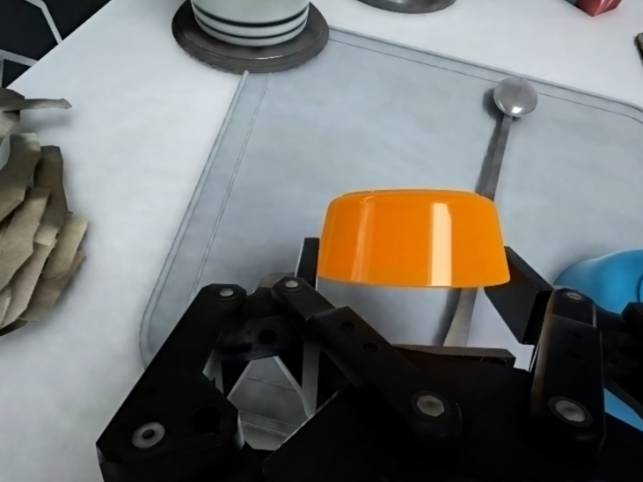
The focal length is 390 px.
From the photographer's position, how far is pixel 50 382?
0.191 m

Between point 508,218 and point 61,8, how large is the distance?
0.393m

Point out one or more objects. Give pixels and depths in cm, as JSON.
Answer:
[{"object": "plant saucer", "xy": [312, 47], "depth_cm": 35.1}, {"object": "spoon", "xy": [514, 95], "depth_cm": 32.6}, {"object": "orange bowl", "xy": [357, 235], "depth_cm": 12.8}]

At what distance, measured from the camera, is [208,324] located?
0.097 meters

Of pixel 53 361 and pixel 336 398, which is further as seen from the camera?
pixel 53 361

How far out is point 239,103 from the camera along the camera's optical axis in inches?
12.24

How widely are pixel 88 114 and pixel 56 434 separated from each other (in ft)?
0.719

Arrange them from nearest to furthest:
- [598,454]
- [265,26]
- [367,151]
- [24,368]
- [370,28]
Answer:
[598,454] → [24,368] → [367,151] → [265,26] → [370,28]

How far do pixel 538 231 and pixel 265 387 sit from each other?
0.215 metres

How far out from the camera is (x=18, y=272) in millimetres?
190

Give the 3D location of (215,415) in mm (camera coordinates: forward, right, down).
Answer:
(70, -19, 31)

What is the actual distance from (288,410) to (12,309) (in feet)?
0.442

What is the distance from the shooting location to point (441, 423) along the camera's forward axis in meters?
0.066

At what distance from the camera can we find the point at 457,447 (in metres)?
0.069

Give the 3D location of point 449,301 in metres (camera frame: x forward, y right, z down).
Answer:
(0.236, 0.078, 0.037)

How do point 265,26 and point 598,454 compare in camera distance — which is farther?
point 265,26

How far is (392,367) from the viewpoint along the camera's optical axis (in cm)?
7.8

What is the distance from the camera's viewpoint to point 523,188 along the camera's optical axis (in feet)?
0.971
